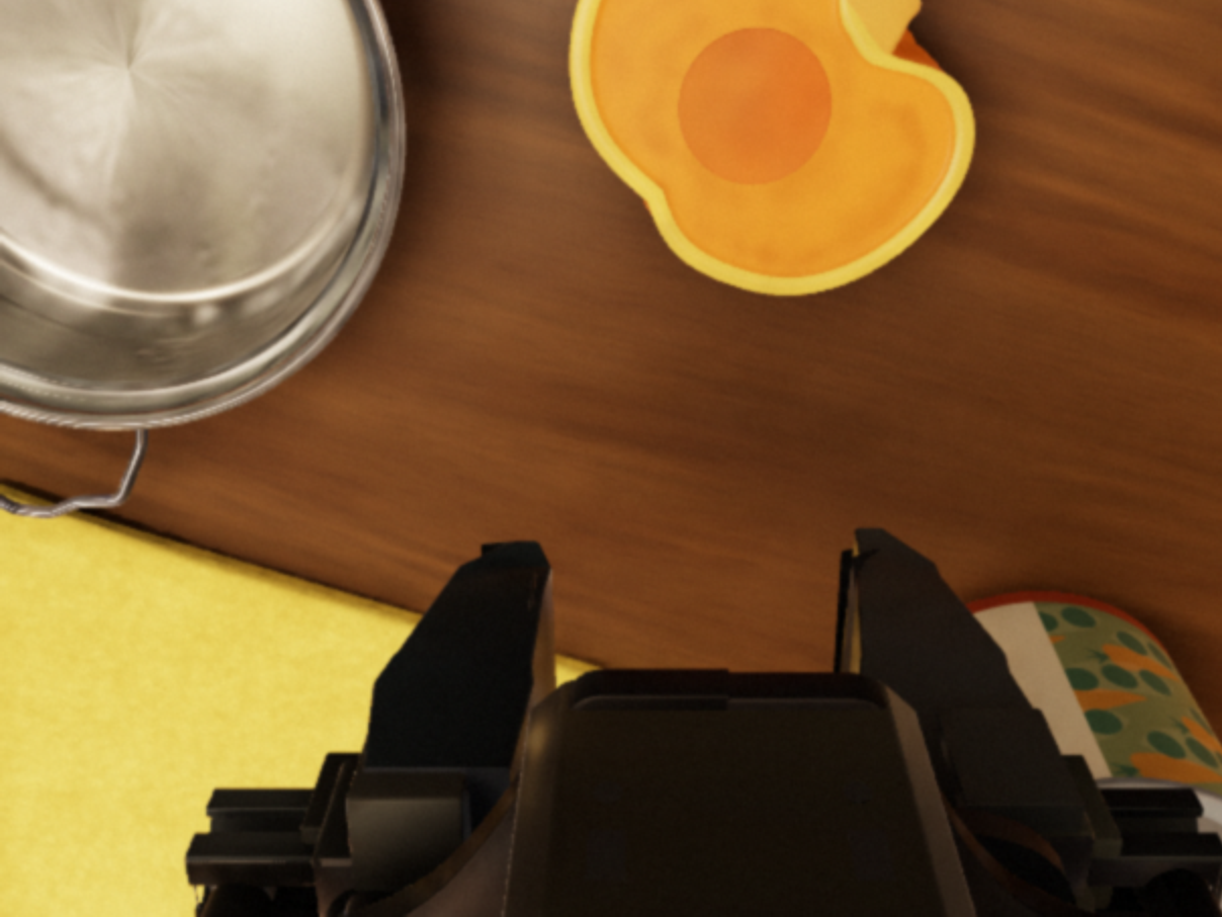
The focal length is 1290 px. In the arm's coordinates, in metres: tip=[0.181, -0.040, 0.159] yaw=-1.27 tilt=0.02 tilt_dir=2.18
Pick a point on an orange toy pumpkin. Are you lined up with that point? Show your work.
Orange toy pumpkin: at (713, 104)
Spot straight below the gripper: (689, 399)
Error right in the image ≈ 0.003 m
Error up in the image ≈ 0.058 m
Image right, in the arm's axes = (cos(yaw), sin(yaw)) = (cos(-1.27), sin(-1.27)) = (0.296, -0.955)
Image up, in the arm's axes = (-sin(yaw), cos(yaw)) = (0.955, 0.296)
Move = error right * image right + error up * image up = 0.003 * (0.296, -0.955) + 0.058 * (0.955, 0.296) = (0.056, 0.014) m
Target = tip + move = (0.181, -0.040) + (0.056, 0.014) = (0.237, -0.026) m
Distance to move = sqrt(0.056^2 + 0.014^2) = 0.058 m
Lined up (within 0.02 m)? 0.058 >= 0.02, so no
